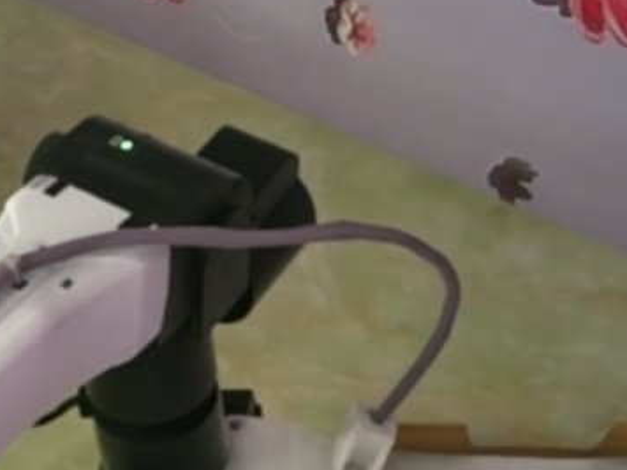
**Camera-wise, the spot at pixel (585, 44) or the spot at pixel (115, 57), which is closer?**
Looking at the spot at pixel (585, 44) and the spot at pixel (115, 57), the camera sits closer to the spot at pixel (585, 44).

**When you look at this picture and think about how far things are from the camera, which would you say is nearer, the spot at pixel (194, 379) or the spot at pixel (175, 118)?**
Between the spot at pixel (194, 379) and the spot at pixel (175, 118), the one more in the foreground is the spot at pixel (194, 379).

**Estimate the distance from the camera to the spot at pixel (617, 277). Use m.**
From where the picture was taken, the spot at pixel (617, 277) is about 1.31 metres away.

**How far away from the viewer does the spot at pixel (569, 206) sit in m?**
Seen from the camera, the spot at pixel (569, 206) lies at a depth of 1.32 metres.

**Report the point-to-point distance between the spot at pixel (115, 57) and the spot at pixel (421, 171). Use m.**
As the crow flies, the spot at pixel (115, 57) to the spot at pixel (421, 171) is 0.24 metres.

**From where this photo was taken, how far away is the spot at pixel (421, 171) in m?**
The z-distance from the camera to the spot at pixel (421, 171) is 1.37 metres.

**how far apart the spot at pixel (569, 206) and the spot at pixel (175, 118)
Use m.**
Straight-line distance, the spot at pixel (569, 206) to the spot at pixel (175, 118): 0.27 metres.

